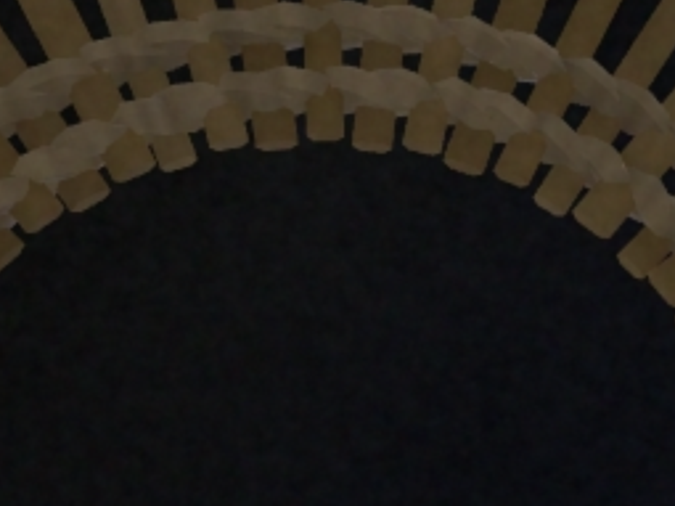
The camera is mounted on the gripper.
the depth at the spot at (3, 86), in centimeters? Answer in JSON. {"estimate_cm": 17.0}
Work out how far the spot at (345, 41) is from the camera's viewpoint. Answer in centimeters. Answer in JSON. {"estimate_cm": 17.4}
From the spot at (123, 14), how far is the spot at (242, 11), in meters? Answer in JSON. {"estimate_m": 0.013}
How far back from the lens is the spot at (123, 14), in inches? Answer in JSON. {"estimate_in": 6.8}
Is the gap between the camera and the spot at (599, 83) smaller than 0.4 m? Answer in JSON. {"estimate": true}
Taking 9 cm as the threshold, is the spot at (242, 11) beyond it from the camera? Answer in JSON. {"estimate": true}
